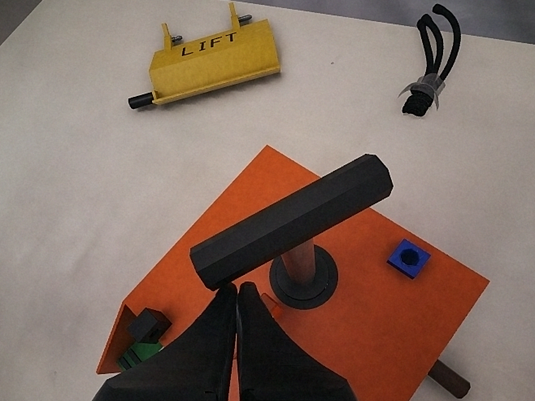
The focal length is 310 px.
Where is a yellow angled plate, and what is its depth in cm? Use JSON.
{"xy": [236, 50], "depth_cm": 39.1}
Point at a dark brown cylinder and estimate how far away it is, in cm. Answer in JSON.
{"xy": [446, 377], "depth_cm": 22.5}
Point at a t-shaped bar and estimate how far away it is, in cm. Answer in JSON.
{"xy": [263, 229], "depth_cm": 10.8}
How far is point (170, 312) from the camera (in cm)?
19.7
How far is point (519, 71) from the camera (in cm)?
33.6
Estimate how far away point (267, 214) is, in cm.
11.0
